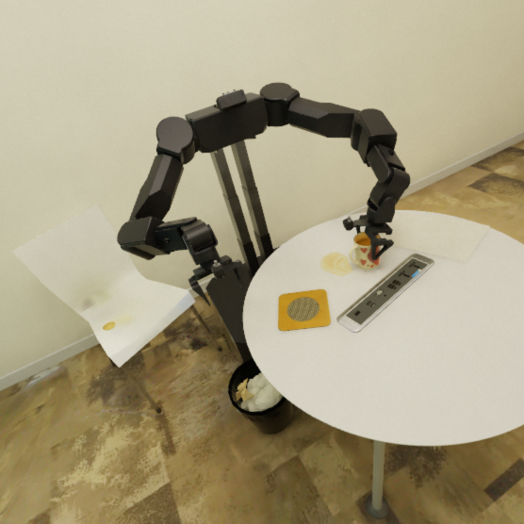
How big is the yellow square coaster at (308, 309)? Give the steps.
Actual size ~ 15.3 cm
Opposite edges: (278, 312), (328, 307)
Apparent size = sqrt((328 - 278)**2 + (312 - 307)**2) = 50 px
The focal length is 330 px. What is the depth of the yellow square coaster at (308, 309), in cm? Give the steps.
Distance from the camera = focal length * actual size / apparent size = 330 * 15.3 / 50 = 101.0 cm
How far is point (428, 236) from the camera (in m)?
1.123
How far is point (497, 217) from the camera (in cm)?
225.8
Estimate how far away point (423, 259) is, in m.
1.040
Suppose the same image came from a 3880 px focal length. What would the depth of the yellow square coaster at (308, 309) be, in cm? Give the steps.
Distance from the camera = focal length * actual size / apparent size = 3880 * 15.3 / 50 = 1187.3 cm
